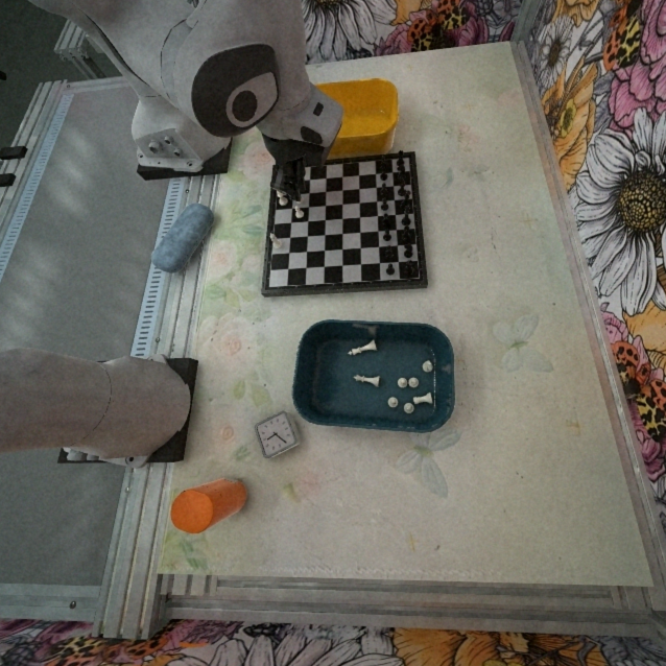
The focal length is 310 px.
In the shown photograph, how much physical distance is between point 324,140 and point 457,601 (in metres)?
0.678

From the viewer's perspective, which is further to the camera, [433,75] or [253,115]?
[433,75]

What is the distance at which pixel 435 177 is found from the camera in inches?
24.39

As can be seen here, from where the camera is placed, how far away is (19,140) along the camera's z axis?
0.890m

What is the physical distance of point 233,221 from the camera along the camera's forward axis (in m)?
0.677

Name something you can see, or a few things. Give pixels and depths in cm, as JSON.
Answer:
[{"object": "blue grey glasses case", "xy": [184, 240], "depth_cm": 63.8}, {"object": "dark blue tray", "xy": [318, 389], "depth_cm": 53.5}, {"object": "small square clock", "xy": [274, 429], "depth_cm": 51.1}]

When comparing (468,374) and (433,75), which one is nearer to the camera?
(468,374)

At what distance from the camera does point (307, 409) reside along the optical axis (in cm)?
49.9

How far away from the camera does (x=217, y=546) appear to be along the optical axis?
0.501m

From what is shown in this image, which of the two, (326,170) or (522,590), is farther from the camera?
(326,170)

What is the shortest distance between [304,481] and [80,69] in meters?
1.431

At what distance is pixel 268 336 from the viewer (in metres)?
0.585

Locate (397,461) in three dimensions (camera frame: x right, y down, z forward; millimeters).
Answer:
(104, 202, 484)

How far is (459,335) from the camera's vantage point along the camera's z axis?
0.520m

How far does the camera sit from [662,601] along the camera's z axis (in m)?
0.385

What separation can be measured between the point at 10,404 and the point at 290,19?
46.7 centimetres

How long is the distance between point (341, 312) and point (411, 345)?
14.2cm

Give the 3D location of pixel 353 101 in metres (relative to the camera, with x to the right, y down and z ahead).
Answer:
(0.049, -0.536, 0.685)
